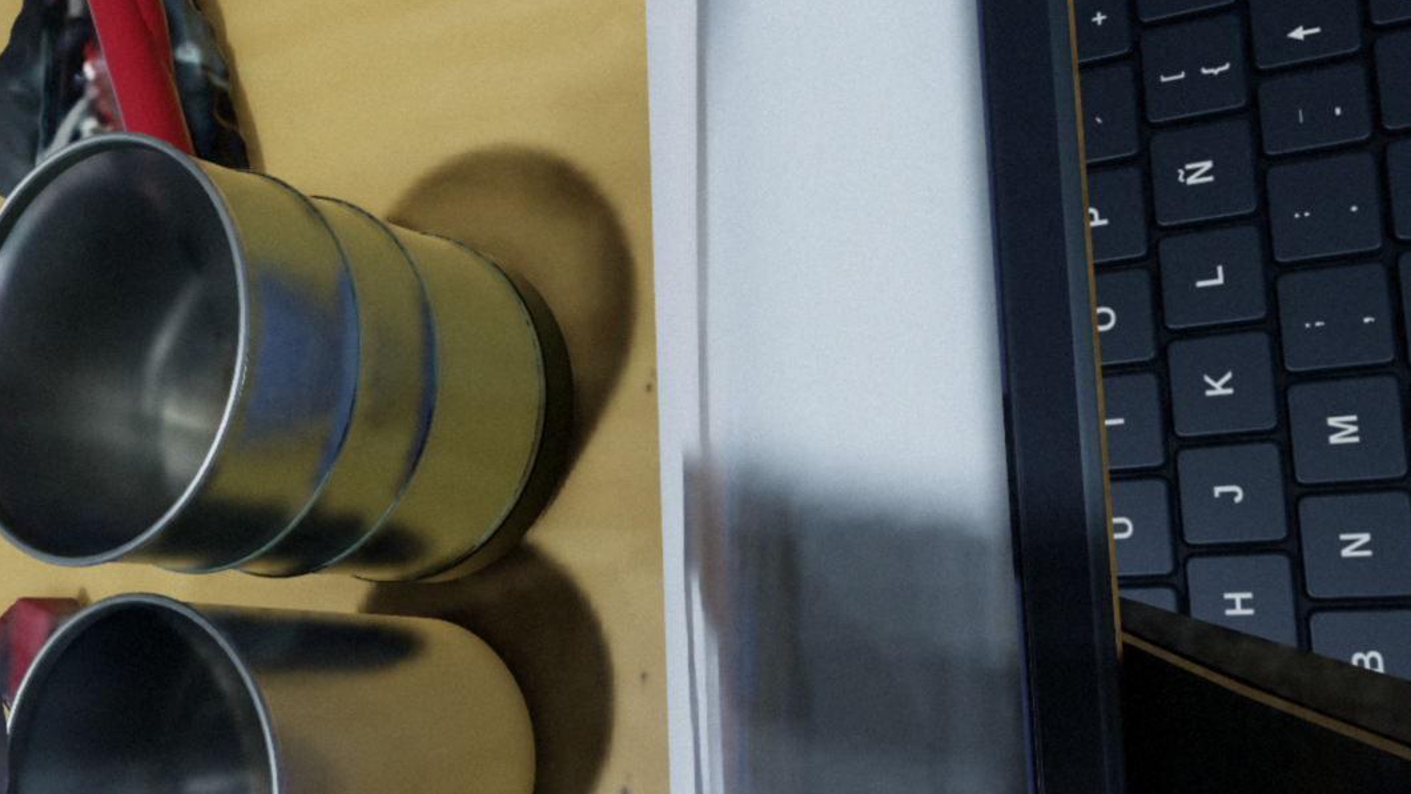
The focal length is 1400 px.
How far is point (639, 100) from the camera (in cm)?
30.9
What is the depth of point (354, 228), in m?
0.267
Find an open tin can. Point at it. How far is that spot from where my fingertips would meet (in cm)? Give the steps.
Where the fingertips would meet: pixel (483, 680), depth ≈ 8.2 cm
Open tin can: pixel (141, 264), depth ≈ 29.0 cm
Ahead = object depth - fingertip depth = 29.0 - 8.2 = 20.8 cm
Right of the fingertips ≈ -8.4 cm
Down from the fingertips ≈ -4.9 cm
Straight-line distance = sqrt(ahead^2 + right^2 + down^2) = sqrt(20.8^2 + (-8.4)^2 + (-4.9)^2) = 23.0 cm
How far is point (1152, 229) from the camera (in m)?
0.230
